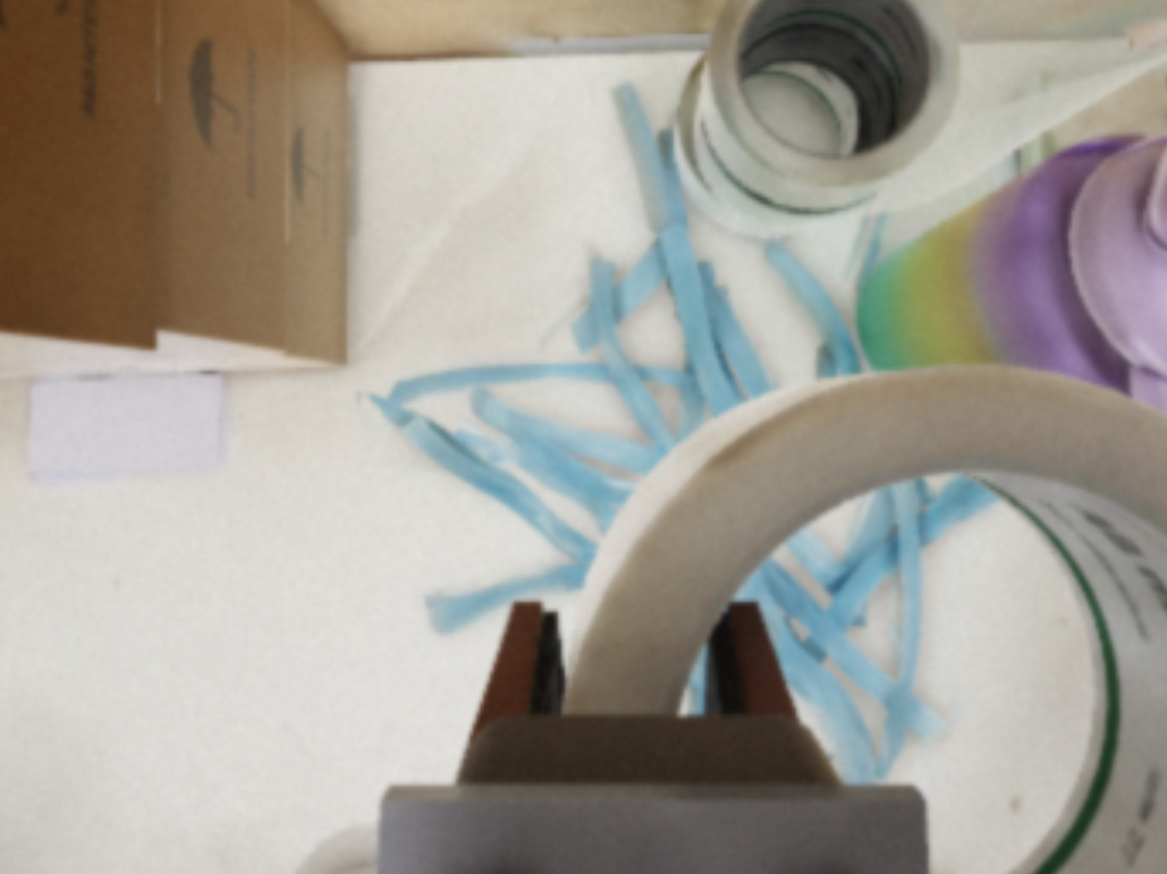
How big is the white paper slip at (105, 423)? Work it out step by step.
Actual size ~ 10.8 cm
Edges: (31, 423), (221, 423)
Size in the image = 221 - 31 = 190 px
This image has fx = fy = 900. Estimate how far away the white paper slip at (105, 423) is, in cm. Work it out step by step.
Distance = focal length * actual size / size in the image = 900 * 10.8 / 190 = 51.2 cm
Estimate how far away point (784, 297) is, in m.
0.51
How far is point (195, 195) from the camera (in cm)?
31.6
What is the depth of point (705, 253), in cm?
51.5
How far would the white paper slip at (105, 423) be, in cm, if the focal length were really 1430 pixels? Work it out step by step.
Distance = focal length * actual size / size in the image = 1430 * 10.8 / 190 = 81.3 cm
